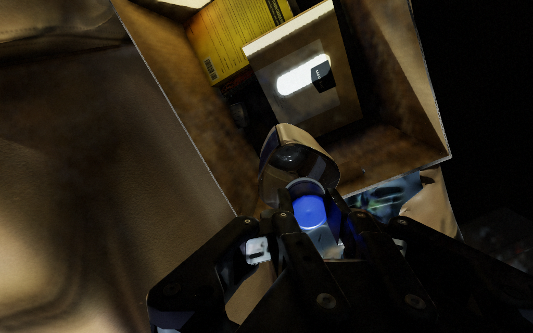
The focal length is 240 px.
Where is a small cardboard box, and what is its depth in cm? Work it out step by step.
Position in the image: (319, 79)
Endpoints: (285, 21), (338, 127)
Size in pixels = √((338 − 285)² + (127 − 21)²) = 119 px
Real size ≈ 22.4 cm
Depth = focal length × real size / size in pixels = 240 × 22.4 / 119 = 45.2 cm
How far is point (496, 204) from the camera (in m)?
1.35
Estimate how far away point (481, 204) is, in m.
1.34
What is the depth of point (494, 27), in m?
0.99
